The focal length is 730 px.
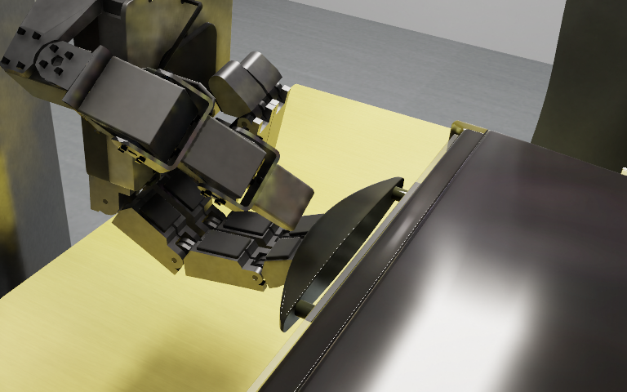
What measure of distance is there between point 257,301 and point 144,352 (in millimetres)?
109

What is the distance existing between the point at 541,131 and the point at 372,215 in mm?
850

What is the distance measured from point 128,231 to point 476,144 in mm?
232

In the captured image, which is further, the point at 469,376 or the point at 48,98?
the point at 48,98

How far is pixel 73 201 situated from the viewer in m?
2.05

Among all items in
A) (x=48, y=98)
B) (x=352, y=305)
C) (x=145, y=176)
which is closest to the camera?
(x=352, y=305)

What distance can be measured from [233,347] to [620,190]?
0.32 metres

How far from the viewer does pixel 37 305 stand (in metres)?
0.63

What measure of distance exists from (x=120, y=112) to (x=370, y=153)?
0.56 m

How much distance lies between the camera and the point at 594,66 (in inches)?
43.23

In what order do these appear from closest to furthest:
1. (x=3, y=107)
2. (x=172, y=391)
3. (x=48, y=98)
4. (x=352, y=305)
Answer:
(x=352, y=305) < (x=48, y=98) < (x=172, y=391) < (x=3, y=107)

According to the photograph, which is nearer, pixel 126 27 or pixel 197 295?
pixel 126 27

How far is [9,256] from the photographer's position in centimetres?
69.0

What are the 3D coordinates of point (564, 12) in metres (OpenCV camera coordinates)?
(0.370, -0.270, 1.079)

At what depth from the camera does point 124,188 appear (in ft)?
1.46

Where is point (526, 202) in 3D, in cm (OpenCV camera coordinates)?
(12.6, 0.4, 43.1)

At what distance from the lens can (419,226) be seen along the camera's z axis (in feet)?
1.33

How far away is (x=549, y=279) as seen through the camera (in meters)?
0.38

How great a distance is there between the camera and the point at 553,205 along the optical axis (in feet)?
1.42

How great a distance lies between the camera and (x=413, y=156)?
0.88 meters

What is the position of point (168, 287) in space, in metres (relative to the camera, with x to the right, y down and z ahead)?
(-0.130, 0.082, 0.658)

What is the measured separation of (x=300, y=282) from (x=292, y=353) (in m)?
0.05

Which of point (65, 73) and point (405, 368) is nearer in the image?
point (405, 368)
